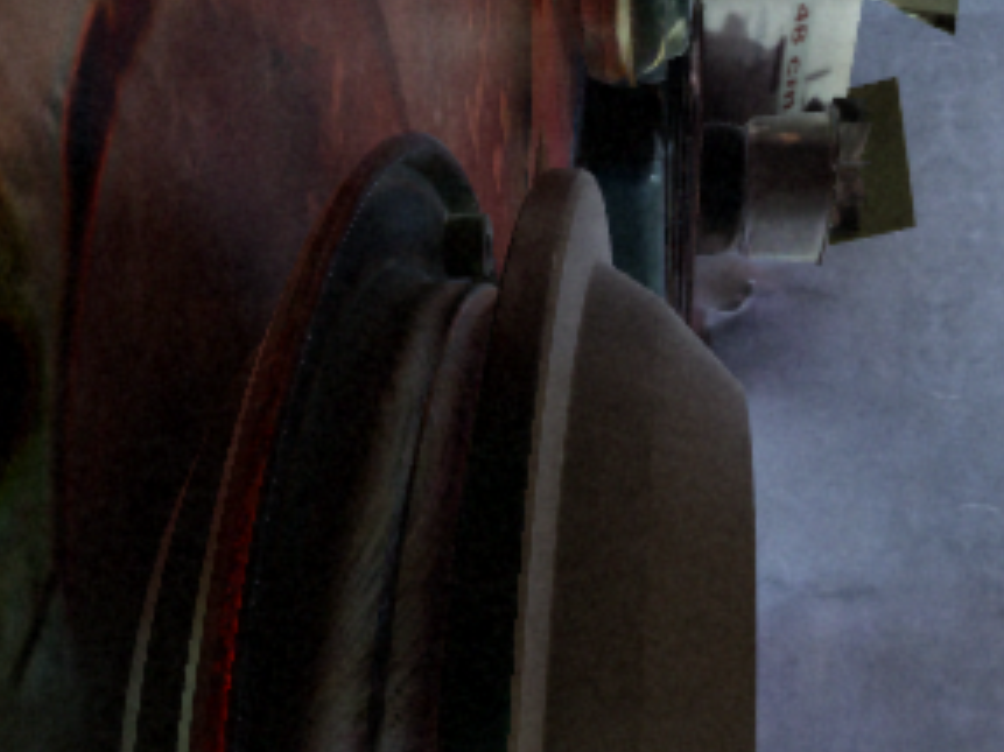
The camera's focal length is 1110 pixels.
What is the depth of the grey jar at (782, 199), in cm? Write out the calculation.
Real size ≈ 9.3 cm
Edges: (779, 258), (787, 115)
Size in pixels = √((787 − 779)² + (258 − 115)²) = 143 px
Depth = focal length × real size / size in pixels = 1110 × 9.3 / 143 = 72.2 cm
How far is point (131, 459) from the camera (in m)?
0.14
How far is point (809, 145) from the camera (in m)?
0.72
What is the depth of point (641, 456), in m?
0.13
